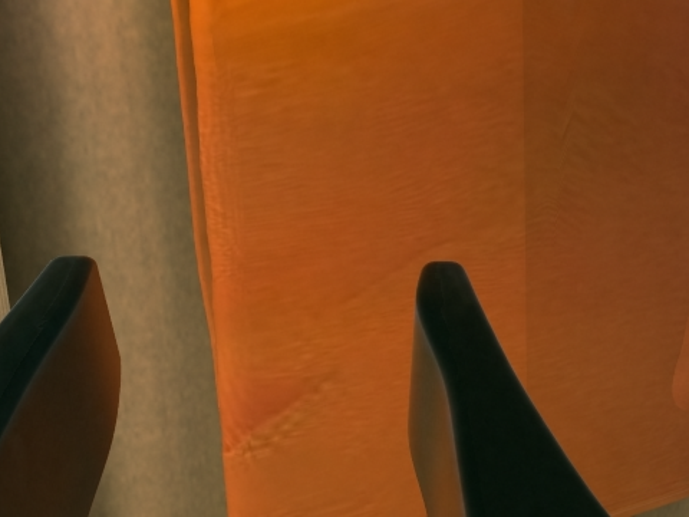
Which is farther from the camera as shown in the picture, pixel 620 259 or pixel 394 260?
pixel 620 259

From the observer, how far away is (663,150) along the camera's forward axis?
307 millimetres

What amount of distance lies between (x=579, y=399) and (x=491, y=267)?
5.7 cm

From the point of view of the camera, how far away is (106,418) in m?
0.133

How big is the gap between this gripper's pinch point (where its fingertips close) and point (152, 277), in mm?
154

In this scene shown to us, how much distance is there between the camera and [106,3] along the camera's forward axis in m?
0.261

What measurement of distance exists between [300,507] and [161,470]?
42 mm

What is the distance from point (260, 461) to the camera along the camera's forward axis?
0.930 feet

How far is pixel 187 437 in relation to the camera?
29.8 cm

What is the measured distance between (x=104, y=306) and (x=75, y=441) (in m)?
0.019

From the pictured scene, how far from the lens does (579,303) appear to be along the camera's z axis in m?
0.306

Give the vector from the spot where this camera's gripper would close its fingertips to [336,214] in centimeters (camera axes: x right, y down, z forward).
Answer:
(0.8, -1.8, 13.6)

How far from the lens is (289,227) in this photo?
268mm

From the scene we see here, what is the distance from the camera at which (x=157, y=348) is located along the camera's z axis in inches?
11.36

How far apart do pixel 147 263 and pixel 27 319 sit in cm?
16.6

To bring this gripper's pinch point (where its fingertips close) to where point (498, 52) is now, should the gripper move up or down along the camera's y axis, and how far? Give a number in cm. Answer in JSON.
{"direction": "up", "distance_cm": 6.1}

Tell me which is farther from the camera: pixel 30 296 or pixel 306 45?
pixel 306 45

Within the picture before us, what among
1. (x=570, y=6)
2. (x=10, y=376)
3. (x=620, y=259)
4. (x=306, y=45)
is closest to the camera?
(x=10, y=376)

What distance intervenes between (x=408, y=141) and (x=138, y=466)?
120 mm

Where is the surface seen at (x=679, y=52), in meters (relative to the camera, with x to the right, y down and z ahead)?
(0.098, -0.061, 0.301)

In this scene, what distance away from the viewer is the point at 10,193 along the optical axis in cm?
26.5

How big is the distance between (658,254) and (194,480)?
0.511 feet

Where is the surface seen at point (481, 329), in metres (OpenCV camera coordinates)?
(0.015, 0.008, 0.114)

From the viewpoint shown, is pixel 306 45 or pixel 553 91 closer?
pixel 306 45

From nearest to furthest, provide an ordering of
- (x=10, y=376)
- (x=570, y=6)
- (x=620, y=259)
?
(x=10, y=376)
(x=570, y=6)
(x=620, y=259)

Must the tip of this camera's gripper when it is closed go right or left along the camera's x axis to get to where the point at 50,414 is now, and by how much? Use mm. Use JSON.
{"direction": "left", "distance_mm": 22}

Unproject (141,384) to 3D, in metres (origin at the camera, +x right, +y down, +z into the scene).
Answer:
(-0.057, 0.035, 0.290)
